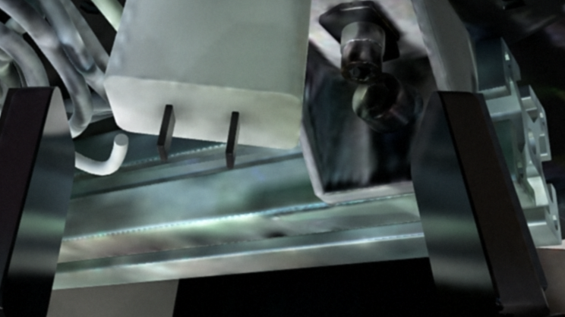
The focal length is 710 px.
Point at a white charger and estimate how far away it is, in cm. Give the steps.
Pixel: (192, 70)
Edge pixels: (111, 50), (305, 69)
Size in the image = sqrt((305 - 111)^2 + (69 - 50)^2) = 195 px
Real size: about 3.6 cm
Distance = focal length * real size / size in the image = 710 * 3.6 / 195 = 13.1 cm
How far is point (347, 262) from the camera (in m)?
0.209
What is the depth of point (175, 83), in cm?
12.8
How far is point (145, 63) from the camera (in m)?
0.130
